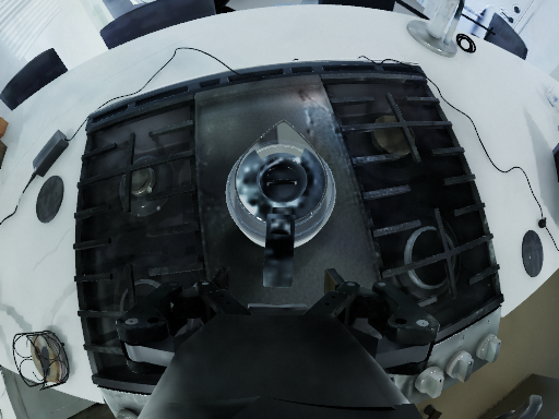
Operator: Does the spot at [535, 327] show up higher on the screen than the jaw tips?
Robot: No.
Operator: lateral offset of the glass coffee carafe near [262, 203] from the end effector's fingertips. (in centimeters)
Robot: Just about 1.5cm to the left.
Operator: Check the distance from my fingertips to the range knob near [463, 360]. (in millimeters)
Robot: It measures 369mm.
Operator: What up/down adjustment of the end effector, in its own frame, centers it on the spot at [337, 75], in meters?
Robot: Go 0.292m up.
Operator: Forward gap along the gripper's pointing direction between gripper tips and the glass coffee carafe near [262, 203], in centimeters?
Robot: Roughly 4.5cm.
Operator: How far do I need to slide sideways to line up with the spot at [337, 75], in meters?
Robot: Around 0.112m to the right.
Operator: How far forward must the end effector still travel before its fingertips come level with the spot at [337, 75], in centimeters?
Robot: Around 22.8cm forward.
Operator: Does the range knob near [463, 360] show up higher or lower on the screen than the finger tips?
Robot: In the camera image, the range knob near [463, 360] appears lower than the finger tips.
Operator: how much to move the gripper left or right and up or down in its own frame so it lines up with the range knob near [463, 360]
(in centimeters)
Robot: Move 30.5cm to the right and 19.9cm down.
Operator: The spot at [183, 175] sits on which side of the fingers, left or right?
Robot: Going by the photo, left.
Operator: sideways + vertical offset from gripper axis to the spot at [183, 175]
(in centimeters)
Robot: Move 17.3cm to the left and 10.2cm up.
